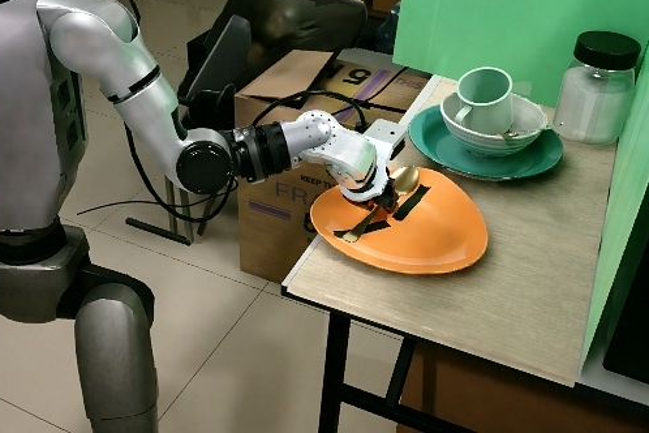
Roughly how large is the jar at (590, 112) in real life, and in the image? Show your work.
Physical span ≈ 13.4 cm
Endpoints: (582, 144), (601, 69)
Span in the image = √((601 − 582)² + (144 − 69)²) = 77 px
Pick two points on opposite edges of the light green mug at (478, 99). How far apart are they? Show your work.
Physical span ≈ 8.5 cm
Endpoints: (458, 98), (512, 102)
Span in the image = √((512 − 458)² + (102 − 98)²) = 54 px
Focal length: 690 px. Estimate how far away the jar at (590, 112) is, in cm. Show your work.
Distance = focal length × physical span ÷ span in the image = 690 × 13.4 ÷ 77 = 120.1 cm
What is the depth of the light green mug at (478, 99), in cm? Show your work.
Distance = focal length × physical span ÷ span in the image = 690 × 8.5 ÷ 54 = 108.6 cm
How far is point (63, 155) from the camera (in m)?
0.811
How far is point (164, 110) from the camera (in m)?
0.769
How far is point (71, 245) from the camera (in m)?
0.935
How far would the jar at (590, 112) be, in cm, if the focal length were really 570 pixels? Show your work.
Distance = focal length × physical span ÷ span in the image = 570 × 13.4 ÷ 77 = 99.2 cm
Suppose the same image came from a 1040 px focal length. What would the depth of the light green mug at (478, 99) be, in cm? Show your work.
Distance = focal length × physical span ÷ span in the image = 1040 × 8.5 ÷ 54 = 163.7 cm
